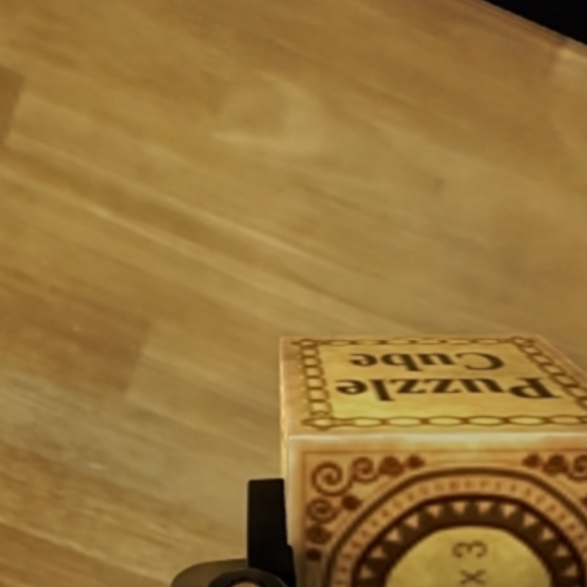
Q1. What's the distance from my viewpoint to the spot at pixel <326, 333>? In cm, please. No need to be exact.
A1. 26 cm

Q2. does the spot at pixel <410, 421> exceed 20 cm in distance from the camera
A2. nope

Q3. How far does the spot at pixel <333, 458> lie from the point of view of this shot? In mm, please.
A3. 130 mm

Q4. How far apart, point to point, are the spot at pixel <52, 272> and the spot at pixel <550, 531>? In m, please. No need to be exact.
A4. 0.17 m

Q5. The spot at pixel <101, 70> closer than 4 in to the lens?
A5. nope

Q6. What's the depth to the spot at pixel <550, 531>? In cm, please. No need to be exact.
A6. 13 cm

